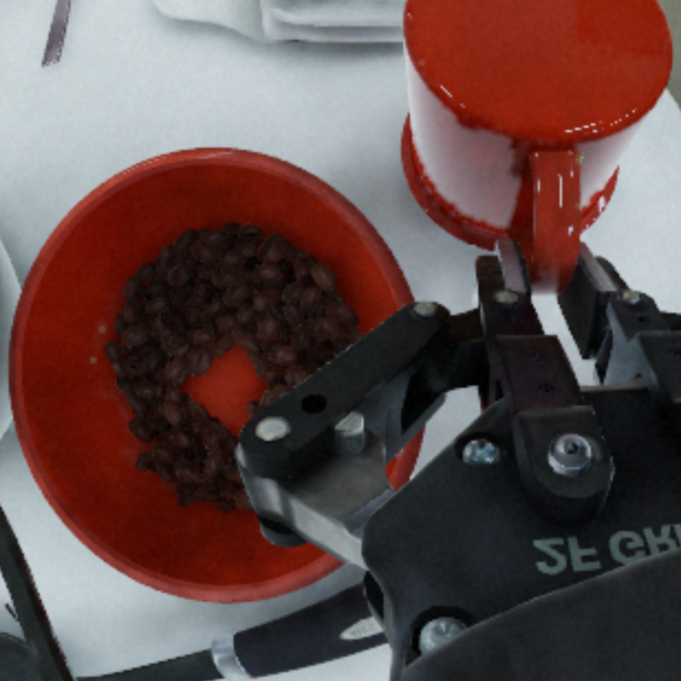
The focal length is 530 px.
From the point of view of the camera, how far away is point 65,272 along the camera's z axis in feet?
0.652

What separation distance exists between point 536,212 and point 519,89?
0.031 metres

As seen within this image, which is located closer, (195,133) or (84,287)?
(84,287)

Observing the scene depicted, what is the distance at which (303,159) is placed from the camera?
236mm

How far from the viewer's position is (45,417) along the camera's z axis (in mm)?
194

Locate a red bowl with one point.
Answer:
(69, 353)

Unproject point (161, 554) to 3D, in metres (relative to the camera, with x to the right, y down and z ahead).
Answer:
(-0.067, 0.083, 0.184)

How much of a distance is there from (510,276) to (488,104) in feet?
0.147

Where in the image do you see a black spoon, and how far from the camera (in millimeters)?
[347,622], 190 millimeters

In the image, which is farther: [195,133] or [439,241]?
[195,133]

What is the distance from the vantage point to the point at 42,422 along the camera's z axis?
192mm

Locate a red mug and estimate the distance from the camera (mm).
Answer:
(525, 14), 114 mm

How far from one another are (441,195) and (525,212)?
33 millimetres

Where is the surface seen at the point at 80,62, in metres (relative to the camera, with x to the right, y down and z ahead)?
(-0.165, -0.155, 0.264)

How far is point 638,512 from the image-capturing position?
0.066 m

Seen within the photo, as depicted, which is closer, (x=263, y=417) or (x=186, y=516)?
(x=263, y=417)

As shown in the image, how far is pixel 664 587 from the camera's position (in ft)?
0.111

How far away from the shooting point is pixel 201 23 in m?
0.254

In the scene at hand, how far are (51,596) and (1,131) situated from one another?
26.8 centimetres

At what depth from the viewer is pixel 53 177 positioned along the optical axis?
0.258 metres
